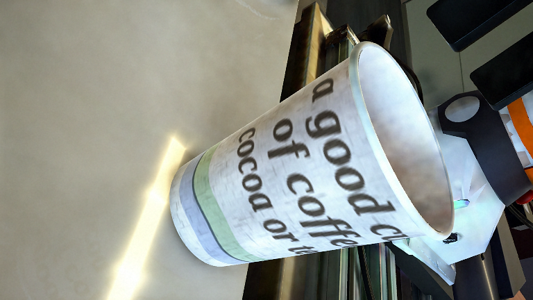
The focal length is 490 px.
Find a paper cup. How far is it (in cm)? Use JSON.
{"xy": [370, 162], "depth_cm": 17.2}
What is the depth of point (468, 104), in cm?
48.4
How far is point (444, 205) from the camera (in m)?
0.219
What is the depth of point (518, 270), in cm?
92.4
